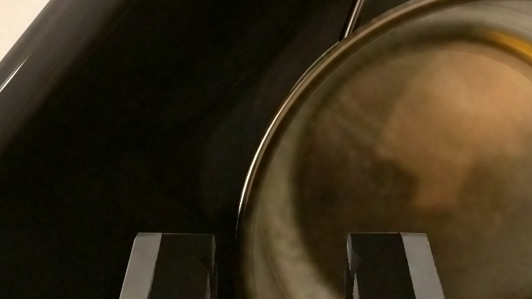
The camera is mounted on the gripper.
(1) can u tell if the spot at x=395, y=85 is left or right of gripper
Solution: right
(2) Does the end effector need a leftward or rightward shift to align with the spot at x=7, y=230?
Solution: left
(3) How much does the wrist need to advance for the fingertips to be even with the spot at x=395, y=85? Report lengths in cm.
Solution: 6.6
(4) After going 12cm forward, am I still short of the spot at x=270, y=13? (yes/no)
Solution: no
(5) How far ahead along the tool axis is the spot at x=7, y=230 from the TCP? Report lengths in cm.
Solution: 1.0
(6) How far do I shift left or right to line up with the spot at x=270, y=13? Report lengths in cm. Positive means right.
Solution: -0.3
